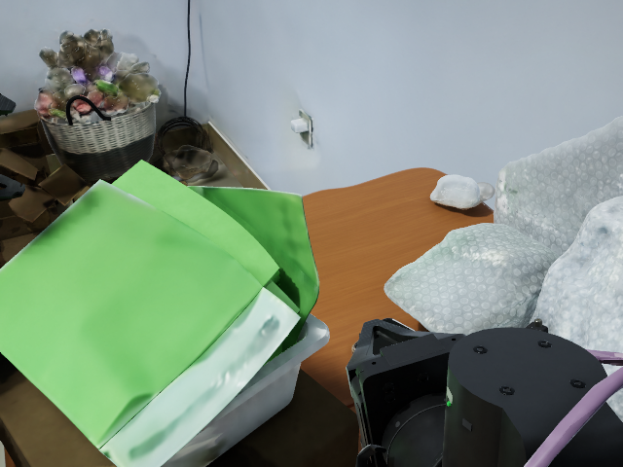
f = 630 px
The scene depth at the green mailer bag near column 157, row 309 is 0.49m.
The actual distance between the woven basket near column 123, row 151 and the green mailer bag near column 157, row 309 is close to 2.00m.
Measured from the camera, the closer of the spot at column 102, row 392 and the spot at column 89, row 181 is the spot at column 102, row 392.
Depth comparison of the spot at column 389, row 93 and the woven basket near column 123, row 151: the farther is the woven basket near column 123, row 151.
Depth-wise, of the spot at column 542, row 334 and the spot at column 323, row 31, the nearer is the spot at column 542, row 334.
